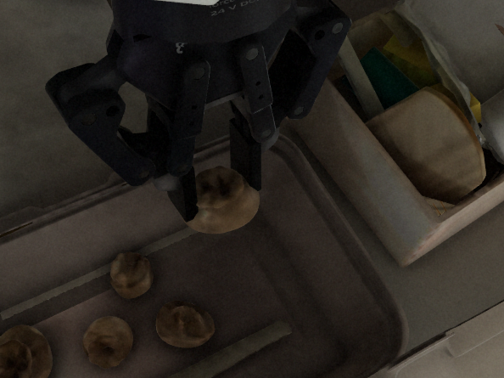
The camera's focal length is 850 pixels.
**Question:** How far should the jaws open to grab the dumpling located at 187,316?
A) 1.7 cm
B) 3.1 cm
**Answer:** B)

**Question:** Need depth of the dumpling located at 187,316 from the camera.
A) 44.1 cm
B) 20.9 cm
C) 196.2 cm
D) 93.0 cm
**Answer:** A)

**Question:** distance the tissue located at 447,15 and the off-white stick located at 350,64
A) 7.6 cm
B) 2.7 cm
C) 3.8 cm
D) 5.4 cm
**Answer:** A)

